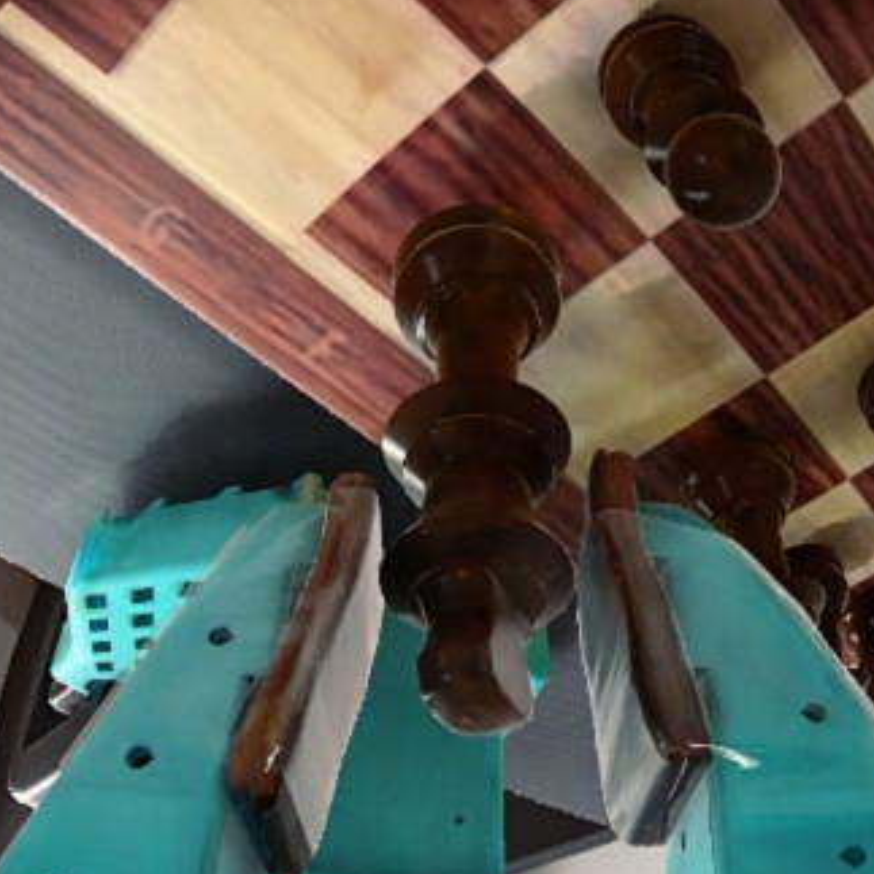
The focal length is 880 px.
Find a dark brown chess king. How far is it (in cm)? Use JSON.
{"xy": [453, 434], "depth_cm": 7.1}
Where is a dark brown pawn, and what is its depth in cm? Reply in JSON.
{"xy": [667, 55], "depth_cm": 8.1}
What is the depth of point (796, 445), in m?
0.130
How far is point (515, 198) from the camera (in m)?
0.102
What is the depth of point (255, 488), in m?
0.176
